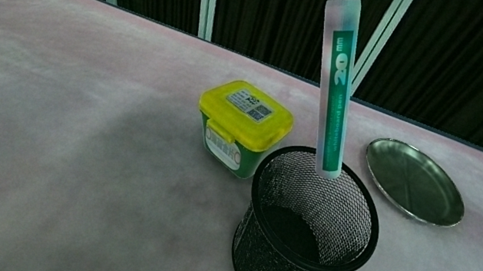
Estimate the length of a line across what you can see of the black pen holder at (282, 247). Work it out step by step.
True size: about 12.4 cm
Edge pixels: (231, 257), (363, 183)
Size in the image = sqrt((363 - 231)^2 + (257 - 183)^2) = 151 px
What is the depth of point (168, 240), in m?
0.195
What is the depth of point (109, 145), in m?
0.245
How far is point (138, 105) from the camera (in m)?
0.298
